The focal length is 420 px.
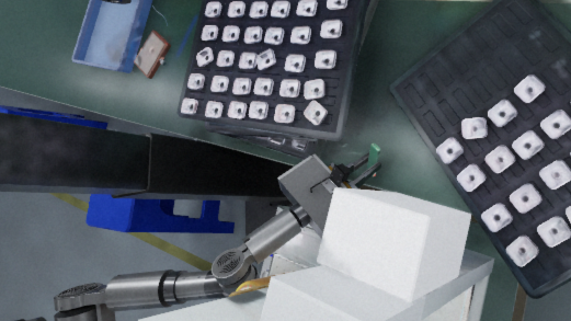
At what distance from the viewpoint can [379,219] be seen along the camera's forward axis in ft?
1.470

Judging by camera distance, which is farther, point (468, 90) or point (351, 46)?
point (351, 46)

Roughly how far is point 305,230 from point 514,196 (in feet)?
1.366

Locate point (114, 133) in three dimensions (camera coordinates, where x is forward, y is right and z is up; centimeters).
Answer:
(111.8, -40.5, 7.4)

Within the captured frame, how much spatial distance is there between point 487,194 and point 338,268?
1.147 feet

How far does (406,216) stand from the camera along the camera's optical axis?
0.430m

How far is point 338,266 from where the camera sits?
474 millimetres

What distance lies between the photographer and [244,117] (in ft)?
2.944

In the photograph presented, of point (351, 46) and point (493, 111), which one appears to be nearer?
point (493, 111)

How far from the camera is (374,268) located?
17.60 inches

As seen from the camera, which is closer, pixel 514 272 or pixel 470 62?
pixel 514 272

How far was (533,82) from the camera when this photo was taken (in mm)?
634

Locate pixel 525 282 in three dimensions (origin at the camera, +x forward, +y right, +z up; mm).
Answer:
(624, 376, -190)

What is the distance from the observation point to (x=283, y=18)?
86.4 cm

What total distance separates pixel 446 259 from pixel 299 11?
1.846 feet

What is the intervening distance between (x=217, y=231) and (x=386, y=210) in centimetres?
153.9

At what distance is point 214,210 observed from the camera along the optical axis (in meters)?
1.897
